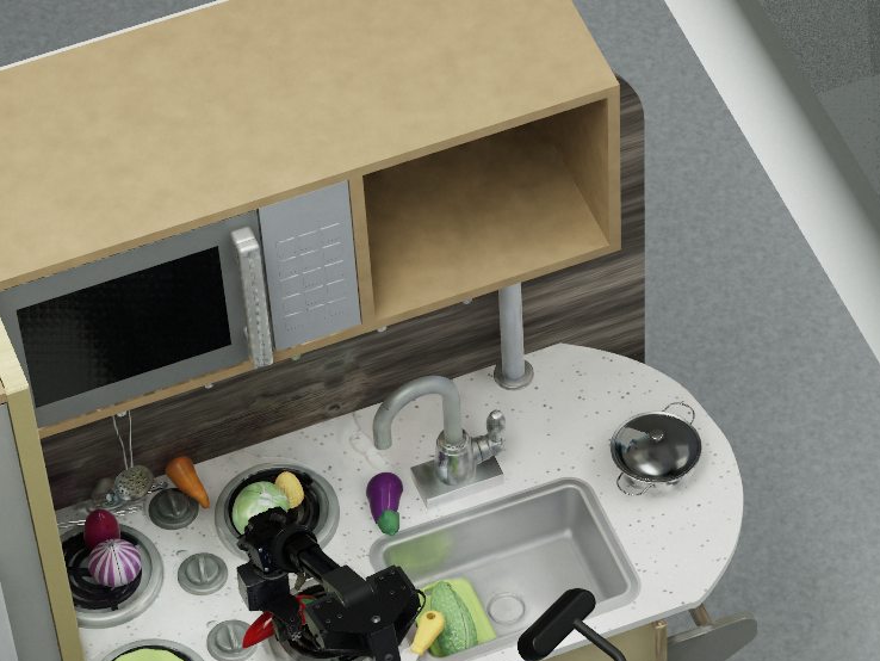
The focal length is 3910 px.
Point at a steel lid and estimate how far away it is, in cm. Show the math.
Position in the image: (650, 439)
Edges: (615, 447), (698, 447)
Size in the image = 698 - 615 = 83 px
True size ≈ 9.0 cm
Distance from the camera = focal length · true size / size in the image = 3910 · 9.0 / 83 = 424.0 cm
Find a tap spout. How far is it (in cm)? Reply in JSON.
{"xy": [385, 413], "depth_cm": 409.6}
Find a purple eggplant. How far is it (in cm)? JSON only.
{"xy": [386, 507], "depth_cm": 422.8}
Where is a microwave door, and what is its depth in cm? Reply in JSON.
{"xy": [134, 341], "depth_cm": 370.1}
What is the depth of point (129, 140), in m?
3.661
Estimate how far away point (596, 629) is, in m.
4.138
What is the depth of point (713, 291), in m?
5.110
